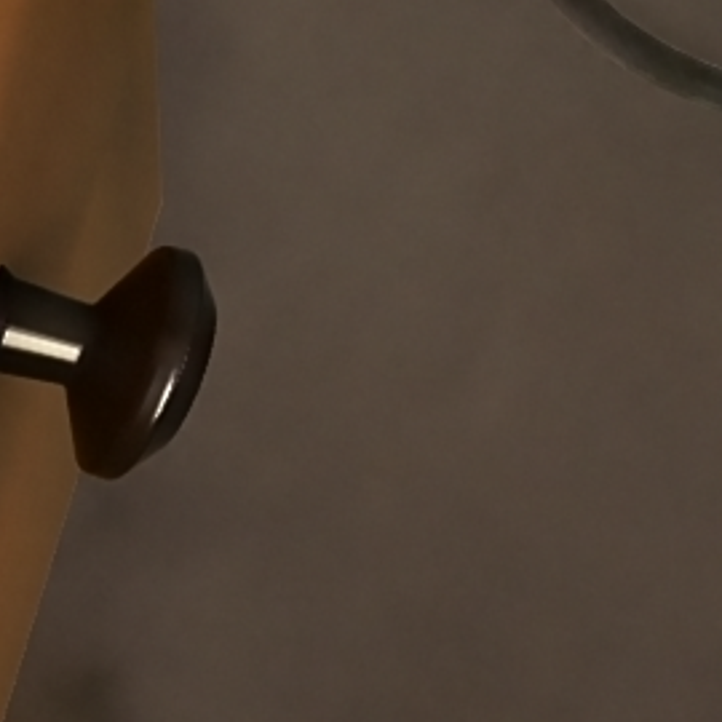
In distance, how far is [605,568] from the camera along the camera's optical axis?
37.93 inches

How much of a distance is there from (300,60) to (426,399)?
11.9 centimetres

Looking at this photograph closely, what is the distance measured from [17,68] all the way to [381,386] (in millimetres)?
605

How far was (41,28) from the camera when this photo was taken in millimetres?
391

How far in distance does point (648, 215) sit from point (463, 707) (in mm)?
170

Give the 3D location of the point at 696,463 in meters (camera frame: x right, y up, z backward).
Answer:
(0.095, -0.029, -0.982)

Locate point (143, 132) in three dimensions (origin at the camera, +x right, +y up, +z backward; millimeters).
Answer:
(-30, 31, -474)

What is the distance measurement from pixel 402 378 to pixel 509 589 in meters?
0.071

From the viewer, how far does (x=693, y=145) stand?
1035 millimetres

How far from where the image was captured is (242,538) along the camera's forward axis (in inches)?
37.68

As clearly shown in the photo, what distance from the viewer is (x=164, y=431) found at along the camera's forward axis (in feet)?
1.283

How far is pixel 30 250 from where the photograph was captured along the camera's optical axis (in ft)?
1.352

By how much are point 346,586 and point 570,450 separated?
7.8 cm

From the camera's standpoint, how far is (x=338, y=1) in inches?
41.28

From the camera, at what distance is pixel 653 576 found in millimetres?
964

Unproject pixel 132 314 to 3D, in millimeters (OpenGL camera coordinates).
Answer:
(-26, 5, -392)

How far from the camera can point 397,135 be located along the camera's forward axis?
3.369ft
